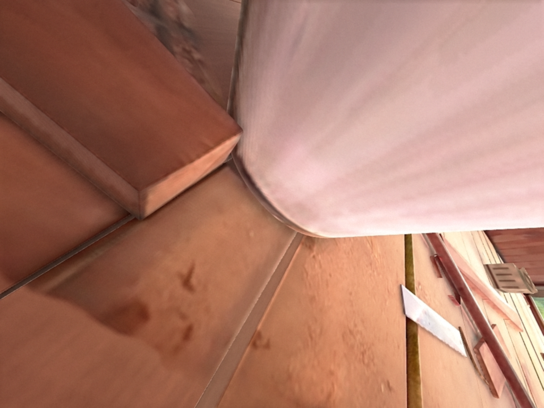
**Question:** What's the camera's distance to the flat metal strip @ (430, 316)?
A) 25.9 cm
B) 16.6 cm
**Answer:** A

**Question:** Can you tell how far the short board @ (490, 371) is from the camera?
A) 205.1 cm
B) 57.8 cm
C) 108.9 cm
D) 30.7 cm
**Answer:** D

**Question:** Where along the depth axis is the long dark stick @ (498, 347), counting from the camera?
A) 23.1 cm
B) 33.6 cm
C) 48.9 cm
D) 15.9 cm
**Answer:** B

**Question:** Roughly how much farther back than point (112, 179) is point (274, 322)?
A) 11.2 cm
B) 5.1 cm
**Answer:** B

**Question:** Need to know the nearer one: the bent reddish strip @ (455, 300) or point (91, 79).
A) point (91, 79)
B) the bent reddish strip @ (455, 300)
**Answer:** A

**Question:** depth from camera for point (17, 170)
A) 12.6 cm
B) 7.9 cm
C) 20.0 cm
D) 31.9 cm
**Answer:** B

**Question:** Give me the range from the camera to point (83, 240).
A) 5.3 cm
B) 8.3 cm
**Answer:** B

